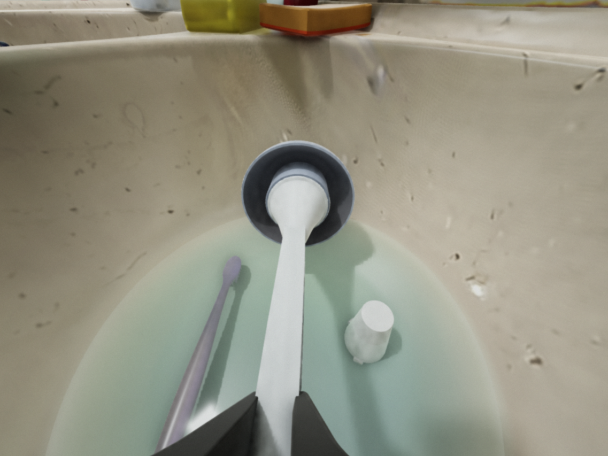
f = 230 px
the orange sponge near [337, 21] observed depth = 9 in
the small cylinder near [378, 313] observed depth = 7 in
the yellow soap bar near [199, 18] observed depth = 8 in
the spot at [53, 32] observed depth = 17 in
